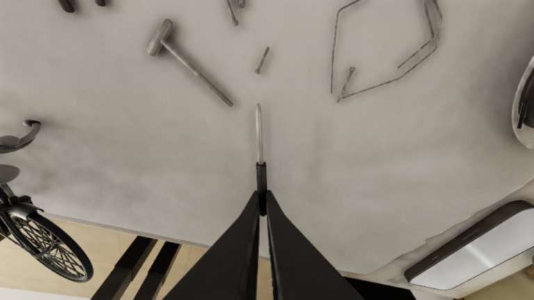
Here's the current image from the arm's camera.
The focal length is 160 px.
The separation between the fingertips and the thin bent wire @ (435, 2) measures 14cm.
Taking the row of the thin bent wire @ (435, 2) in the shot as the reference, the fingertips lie below it.
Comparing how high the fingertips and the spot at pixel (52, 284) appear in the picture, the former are higher.
